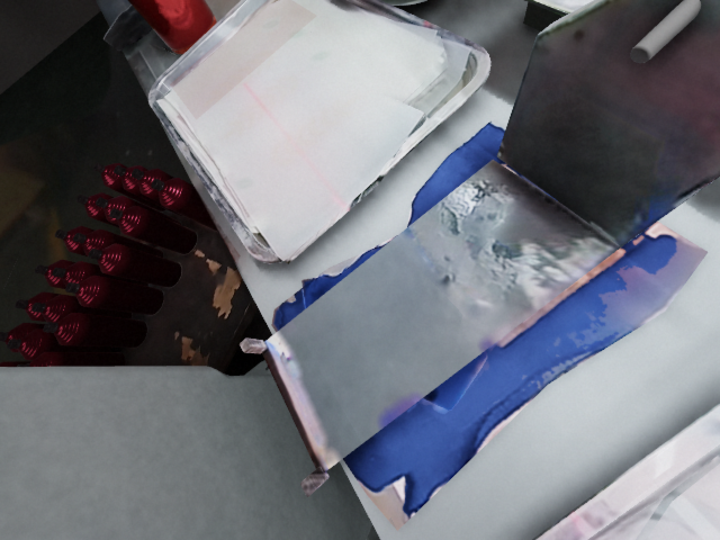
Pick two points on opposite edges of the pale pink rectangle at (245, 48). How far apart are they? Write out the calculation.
Physical size ≈ 17.2 cm
Edge pixels: (183, 102), (297, 3)
Size in the image = √((297 − 183)² + (102 − 3)²) = 151 px
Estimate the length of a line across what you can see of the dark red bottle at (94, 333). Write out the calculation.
Physical size ≈ 7.9 cm
Edge pixels: (94, 346), (95, 315)
Size in the image = √((95 − 94)² + (346 − 315)²) = 31 px
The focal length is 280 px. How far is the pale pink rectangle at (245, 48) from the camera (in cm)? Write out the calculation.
Depth = focal length × physical size ÷ size in the image = 280 × 17.2 ÷ 151 = 31.9 cm
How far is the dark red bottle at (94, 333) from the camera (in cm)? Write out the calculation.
Depth = focal length × physical size ÷ size in the image = 280 × 7.9 ÷ 31 = 71.4 cm
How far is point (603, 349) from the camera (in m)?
0.17
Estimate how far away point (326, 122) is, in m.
0.26
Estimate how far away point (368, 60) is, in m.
0.27
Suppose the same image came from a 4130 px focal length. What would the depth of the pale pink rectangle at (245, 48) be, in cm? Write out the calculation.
Depth = focal length × physical size ÷ size in the image = 4130 × 17.2 ÷ 151 = 470.4 cm
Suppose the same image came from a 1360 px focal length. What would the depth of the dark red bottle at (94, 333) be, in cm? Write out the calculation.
Depth = focal length × physical size ÷ size in the image = 1360 × 7.9 ÷ 31 = 346.6 cm
